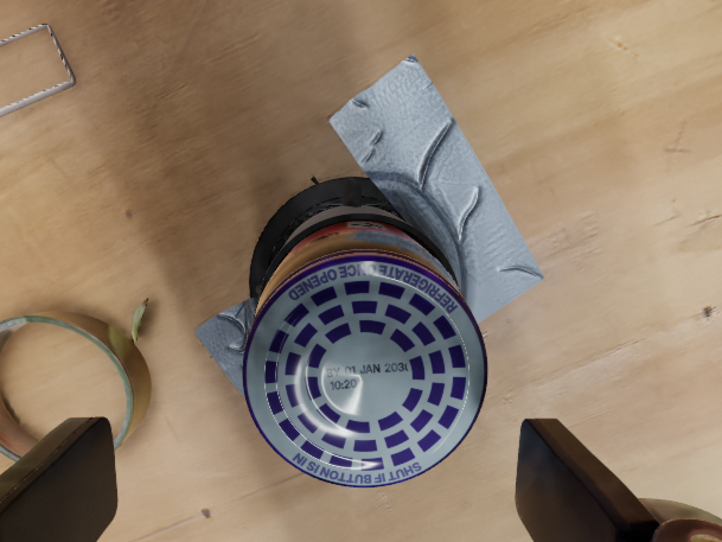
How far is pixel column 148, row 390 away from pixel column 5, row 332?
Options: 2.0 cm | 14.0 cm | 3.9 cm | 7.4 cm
7.4 cm
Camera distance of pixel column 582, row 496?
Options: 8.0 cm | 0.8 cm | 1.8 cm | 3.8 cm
8.0 cm
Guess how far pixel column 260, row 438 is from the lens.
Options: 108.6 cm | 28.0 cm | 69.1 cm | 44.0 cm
28.0 cm
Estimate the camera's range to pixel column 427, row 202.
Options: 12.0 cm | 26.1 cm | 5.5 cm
26.1 cm
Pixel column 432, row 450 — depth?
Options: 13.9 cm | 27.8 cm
13.9 cm
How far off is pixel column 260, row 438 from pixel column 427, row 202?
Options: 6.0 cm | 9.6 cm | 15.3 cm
15.3 cm
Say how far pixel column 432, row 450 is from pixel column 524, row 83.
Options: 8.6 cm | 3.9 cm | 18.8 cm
18.8 cm
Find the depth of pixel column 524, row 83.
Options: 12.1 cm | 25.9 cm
25.9 cm
